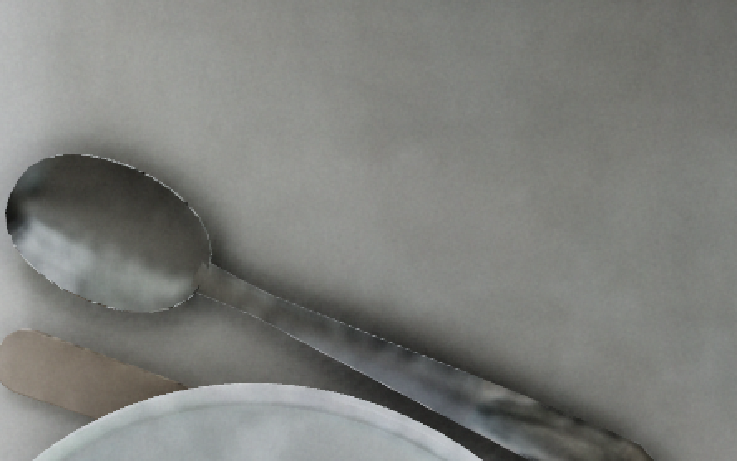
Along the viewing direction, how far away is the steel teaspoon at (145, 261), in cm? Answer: 25.4
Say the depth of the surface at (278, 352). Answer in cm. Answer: 25.1
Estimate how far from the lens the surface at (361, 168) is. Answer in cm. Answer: 24.8
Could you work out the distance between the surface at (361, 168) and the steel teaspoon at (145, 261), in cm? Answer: 4.9
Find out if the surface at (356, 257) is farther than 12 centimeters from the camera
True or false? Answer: true
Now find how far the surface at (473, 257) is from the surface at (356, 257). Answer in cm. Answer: 2.4
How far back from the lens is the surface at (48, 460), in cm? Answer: 21.7
